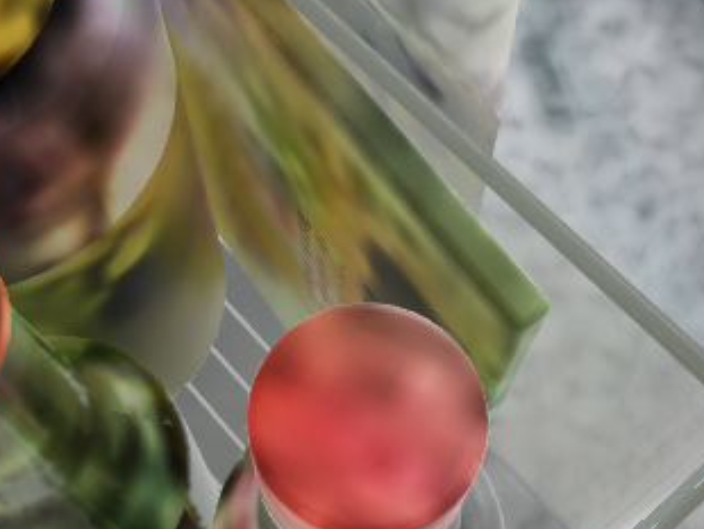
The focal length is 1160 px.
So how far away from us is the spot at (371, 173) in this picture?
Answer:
~162 millimetres.
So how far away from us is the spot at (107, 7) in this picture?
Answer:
~184 millimetres.
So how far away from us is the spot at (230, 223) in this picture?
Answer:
~286 millimetres.
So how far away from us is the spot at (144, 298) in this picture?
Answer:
~238 millimetres.
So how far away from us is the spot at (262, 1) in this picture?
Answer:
~167 millimetres.
